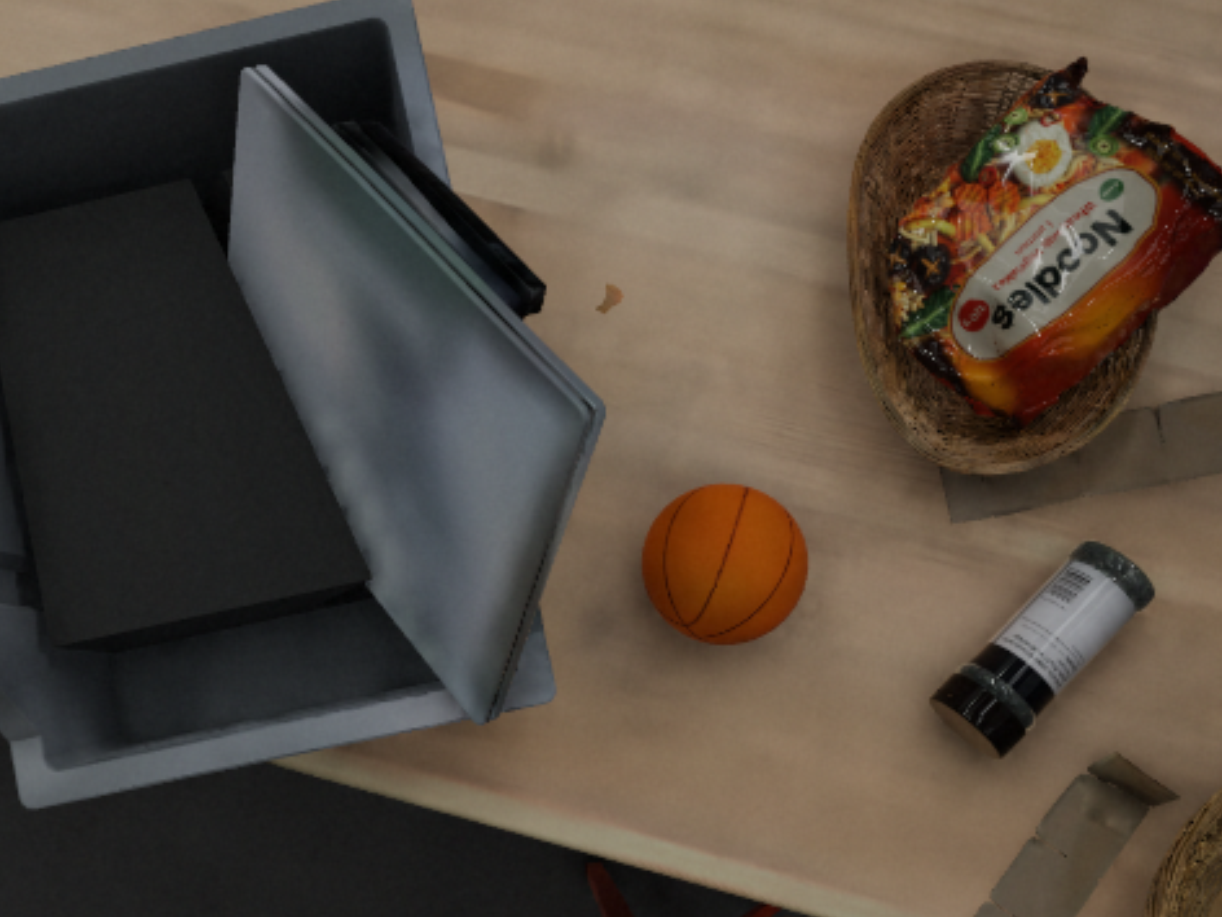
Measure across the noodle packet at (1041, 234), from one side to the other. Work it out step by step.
Actual size ~ 13.0 cm
Edges: (966, 157), (1136, 332)
Size in pixels = sqrt((1136 - 966)**2 + (332 - 157)**2) = 244 px
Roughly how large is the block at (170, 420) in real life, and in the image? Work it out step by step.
Actual size ~ 23.3 cm
Edges: (122, 194), (215, 631)
Size in pixels = sqrt((215 - 122)**2 + (631 - 194)**2) = 447 px
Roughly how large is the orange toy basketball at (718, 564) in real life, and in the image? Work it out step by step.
Actual size ~ 8.7 cm
Edges: (642, 564), (807, 564)
Size in pixels = 807 - 642 = 165 px
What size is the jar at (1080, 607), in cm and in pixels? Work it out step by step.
Actual size ~ 10.3 cm
Edges: (995, 696), (1128, 558)
Size in pixels = sqrt((1128 - 995)**2 + (696 - 558)**2) = 192 px
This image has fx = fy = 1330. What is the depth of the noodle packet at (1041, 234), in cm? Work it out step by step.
Depth = focal length * actual size / size in pixels = 1330 * 13.0 / 244 = 70.9 cm
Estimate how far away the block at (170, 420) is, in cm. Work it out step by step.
Depth = focal length * actual size / size in pixels = 1330 * 23.3 / 447 = 69.3 cm
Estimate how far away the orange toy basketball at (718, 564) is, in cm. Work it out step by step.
Depth = focal length * actual size / size in pixels = 1330 * 8.7 / 165 = 70.1 cm
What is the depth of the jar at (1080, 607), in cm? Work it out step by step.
Depth = focal length * actual size / size in pixels = 1330 * 10.3 / 192 = 71.3 cm
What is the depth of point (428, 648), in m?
0.659
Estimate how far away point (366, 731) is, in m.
0.661
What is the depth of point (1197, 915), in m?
0.742
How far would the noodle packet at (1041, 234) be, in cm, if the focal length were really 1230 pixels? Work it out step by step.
Depth = focal length * actual size / size in pixels = 1230 * 13.0 / 244 = 65.5 cm
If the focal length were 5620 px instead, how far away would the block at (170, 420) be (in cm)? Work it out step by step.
Depth = focal length * actual size / size in pixels = 5620 * 23.3 / 447 = 292.9 cm
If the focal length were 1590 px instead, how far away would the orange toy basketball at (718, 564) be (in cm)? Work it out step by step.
Depth = focal length * actual size / size in pixels = 1590 * 8.7 / 165 = 83.8 cm
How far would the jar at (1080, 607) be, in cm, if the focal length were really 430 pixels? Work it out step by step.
Depth = focal length * actual size / size in pixels = 430 * 10.3 / 192 = 23.1 cm
